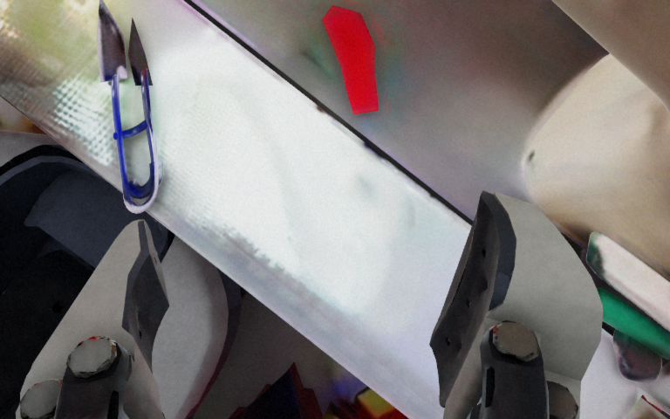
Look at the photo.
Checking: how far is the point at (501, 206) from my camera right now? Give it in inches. 3.6 inches
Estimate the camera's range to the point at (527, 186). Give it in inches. 10.7 inches
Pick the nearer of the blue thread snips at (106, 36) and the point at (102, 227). the blue thread snips at (106, 36)
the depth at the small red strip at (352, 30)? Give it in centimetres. 27.0 centimetres
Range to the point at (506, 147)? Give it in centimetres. 27.2 centimetres
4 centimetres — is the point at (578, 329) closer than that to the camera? no
